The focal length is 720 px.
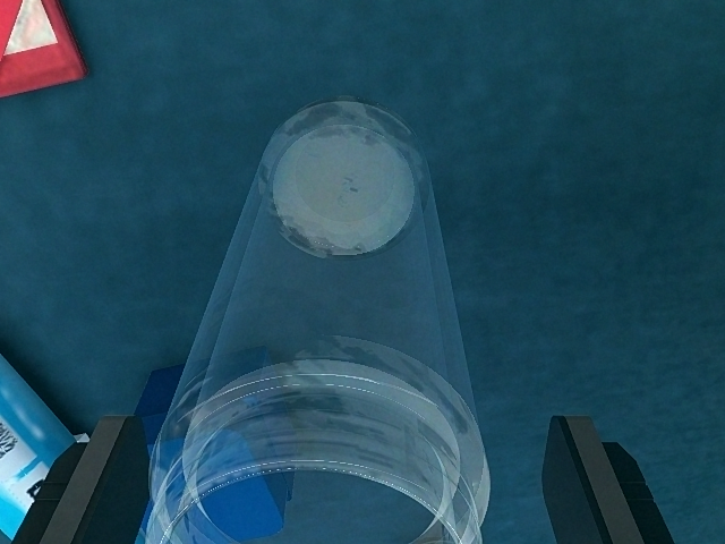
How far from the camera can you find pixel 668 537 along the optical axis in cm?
12.1

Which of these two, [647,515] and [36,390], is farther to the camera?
[36,390]

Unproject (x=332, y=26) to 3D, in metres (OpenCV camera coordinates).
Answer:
(-0.011, -0.089, 0.262)

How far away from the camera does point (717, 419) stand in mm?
354

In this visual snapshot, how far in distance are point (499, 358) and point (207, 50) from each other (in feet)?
0.61

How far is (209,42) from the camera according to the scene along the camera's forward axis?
26.5 cm

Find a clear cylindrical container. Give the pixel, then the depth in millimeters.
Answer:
[320, 294], 146 millimeters

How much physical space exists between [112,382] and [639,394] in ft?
0.83

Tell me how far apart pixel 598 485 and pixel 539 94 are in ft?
0.60

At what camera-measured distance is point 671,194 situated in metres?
0.29

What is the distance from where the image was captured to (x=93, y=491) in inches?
4.91

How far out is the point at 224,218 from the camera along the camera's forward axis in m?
0.30

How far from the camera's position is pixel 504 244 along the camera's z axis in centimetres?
30.6

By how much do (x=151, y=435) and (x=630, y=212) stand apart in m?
0.22

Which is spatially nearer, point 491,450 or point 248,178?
point 248,178

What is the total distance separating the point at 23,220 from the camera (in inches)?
11.85

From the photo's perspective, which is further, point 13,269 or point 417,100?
point 13,269

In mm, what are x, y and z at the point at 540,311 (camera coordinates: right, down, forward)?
(80, 18, 323)
